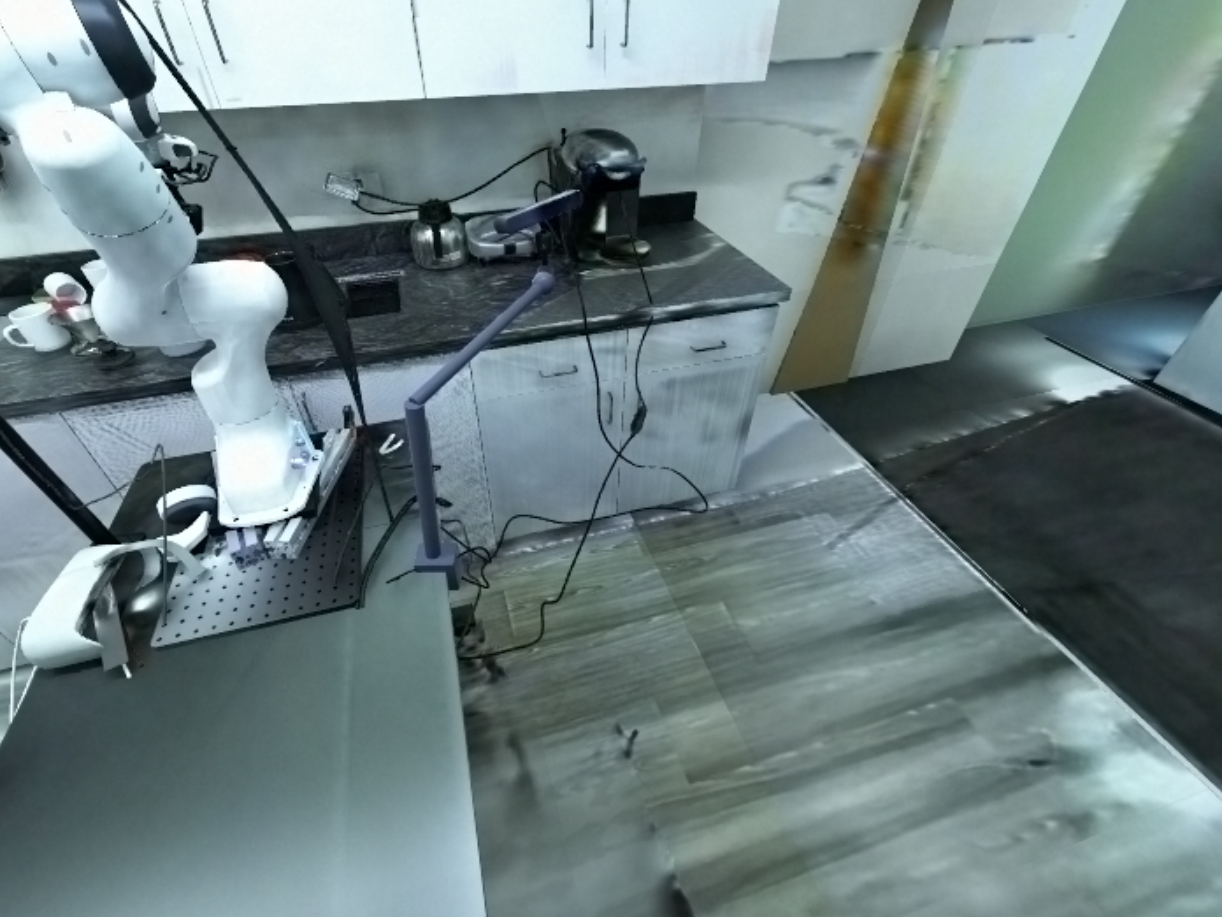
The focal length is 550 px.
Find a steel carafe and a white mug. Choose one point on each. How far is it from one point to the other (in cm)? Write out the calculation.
Steel carafe: pixel (441, 225), depth ≈ 157.3 cm
White mug: pixel (53, 334), depth ≈ 128.4 cm
Difference across the image ≈ 91.6 cm
Depth difference = 157.3 - 128.4 = 28.9 cm
Straight-line distance = √(difference across the image² + depth difference²) = √(91.6² + 28.9²) = 96.1 cm
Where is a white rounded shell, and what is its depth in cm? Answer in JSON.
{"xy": [120, 571], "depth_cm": 93.0}
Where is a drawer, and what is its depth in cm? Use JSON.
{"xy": [727, 332], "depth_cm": 154.7}
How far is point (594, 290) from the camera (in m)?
1.515
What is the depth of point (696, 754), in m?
1.393
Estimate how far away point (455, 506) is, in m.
1.676
